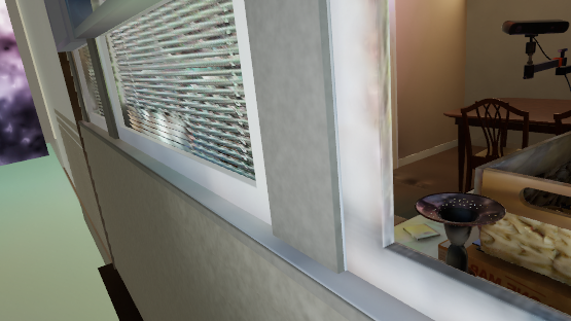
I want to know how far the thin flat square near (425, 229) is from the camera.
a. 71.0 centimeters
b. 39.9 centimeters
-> a
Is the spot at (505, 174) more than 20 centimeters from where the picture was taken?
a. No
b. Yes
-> b
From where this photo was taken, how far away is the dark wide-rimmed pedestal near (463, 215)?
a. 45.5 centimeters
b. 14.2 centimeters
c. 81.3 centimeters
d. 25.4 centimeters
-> a
